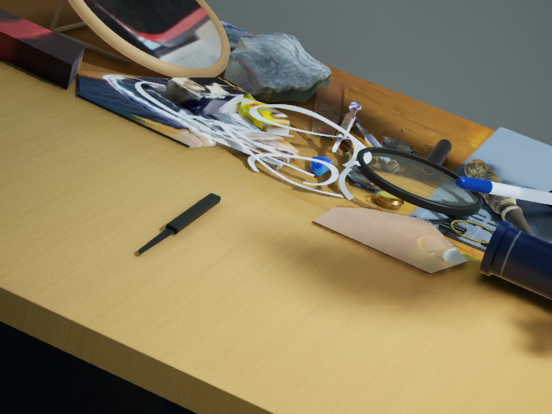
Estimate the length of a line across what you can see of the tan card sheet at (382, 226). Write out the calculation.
Real size ~ 9.6 cm
Edge pixels: (337, 206), (464, 263)
Size in the image = sqrt((464 - 337)**2 + (263 - 206)**2) = 139 px
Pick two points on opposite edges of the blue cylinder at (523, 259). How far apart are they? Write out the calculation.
Real size ~ 3.4 cm
Edge pixels: (515, 283), (533, 235)
Size in the image = sqrt((533 - 515)**2 + (283 - 235)**2) = 51 px
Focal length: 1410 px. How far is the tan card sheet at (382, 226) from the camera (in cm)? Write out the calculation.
Depth = focal length * real size / size in the image = 1410 * 9.6 / 139 = 97.4 cm
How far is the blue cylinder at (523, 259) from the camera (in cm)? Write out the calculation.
Depth = focal length * real size / size in the image = 1410 * 3.4 / 51 = 94.0 cm
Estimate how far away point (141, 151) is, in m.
0.978
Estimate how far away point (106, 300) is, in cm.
77.2
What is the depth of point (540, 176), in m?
1.148
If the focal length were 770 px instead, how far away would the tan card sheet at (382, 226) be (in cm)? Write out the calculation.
Depth = focal length * real size / size in the image = 770 * 9.6 / 139 = 53.2 cm
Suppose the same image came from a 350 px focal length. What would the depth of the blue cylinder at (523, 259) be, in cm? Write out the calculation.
Depth = focal length * real size / size in the image = 350 * 3.4 / 51 = 23.3 cm
